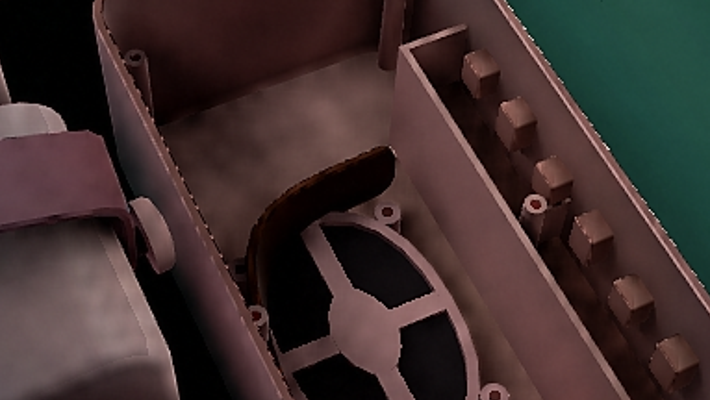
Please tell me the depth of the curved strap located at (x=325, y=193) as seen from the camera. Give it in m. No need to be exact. roughly 0.36 metres
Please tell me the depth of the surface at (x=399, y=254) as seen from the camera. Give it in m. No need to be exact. roughly 0.37 metres
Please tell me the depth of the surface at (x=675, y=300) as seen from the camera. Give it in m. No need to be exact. roughly 0.32 metres
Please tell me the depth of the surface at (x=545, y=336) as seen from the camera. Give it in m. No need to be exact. roughly 0.34 metres
